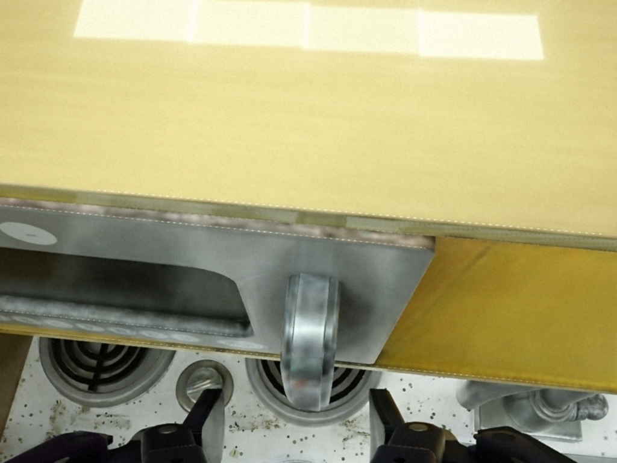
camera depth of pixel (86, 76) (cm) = 15.1
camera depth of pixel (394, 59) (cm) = 15.3
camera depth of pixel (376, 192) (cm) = 13.5
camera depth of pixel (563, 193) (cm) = 13.5
